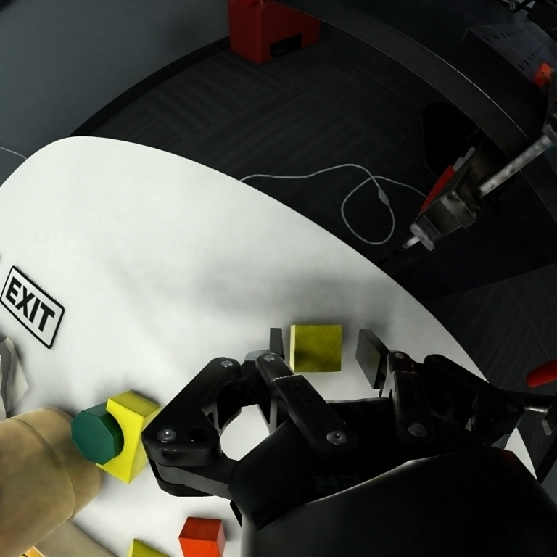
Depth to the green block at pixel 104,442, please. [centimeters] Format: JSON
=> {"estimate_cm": 12.9}
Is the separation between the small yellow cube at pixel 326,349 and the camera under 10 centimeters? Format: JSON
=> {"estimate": false}
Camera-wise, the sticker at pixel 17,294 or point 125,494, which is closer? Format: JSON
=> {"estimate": "point 125,494"}
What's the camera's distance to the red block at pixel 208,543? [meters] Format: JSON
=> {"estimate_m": 0.125}
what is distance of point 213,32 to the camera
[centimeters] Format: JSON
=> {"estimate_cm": 101.9}
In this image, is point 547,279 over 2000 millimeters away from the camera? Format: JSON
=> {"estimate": false}
